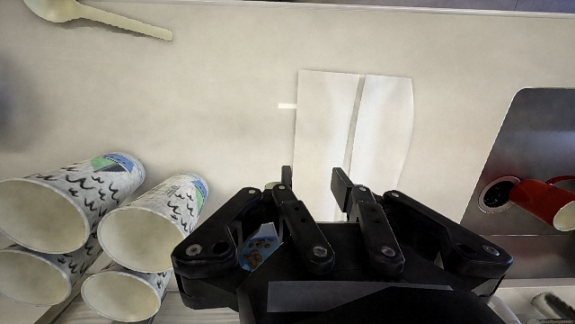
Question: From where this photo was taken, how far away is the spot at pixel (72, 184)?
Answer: 194 millimeters.

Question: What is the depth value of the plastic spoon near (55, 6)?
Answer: 217 millimeters.

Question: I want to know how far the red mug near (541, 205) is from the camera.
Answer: 464 millimeters.

